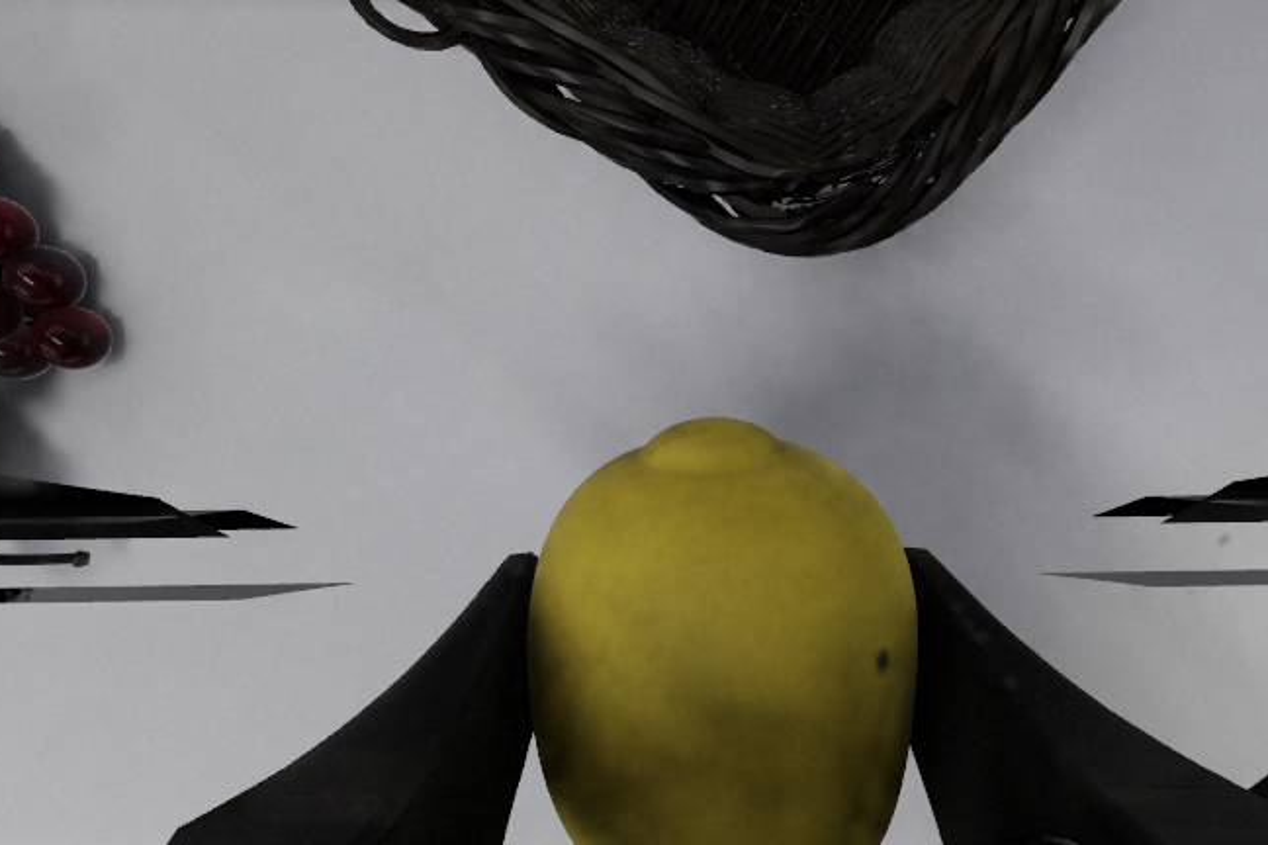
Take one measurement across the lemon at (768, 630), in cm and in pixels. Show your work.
Real size ≈ 5.5 cm
Edges: (528, 630), (917, 630)
Apparent size = 917 − 528 = 389 px
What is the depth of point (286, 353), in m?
0.24
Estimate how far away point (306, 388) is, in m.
0.24
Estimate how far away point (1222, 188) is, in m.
0.21
